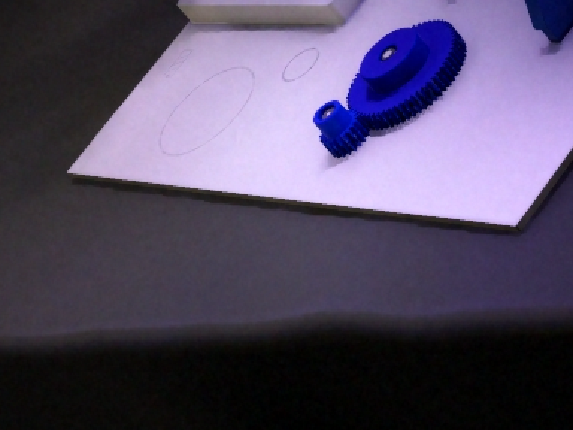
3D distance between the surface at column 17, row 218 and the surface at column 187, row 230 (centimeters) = 16.9
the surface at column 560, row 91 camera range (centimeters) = 104.3
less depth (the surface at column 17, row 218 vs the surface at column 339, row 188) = surface at column 339, row 188
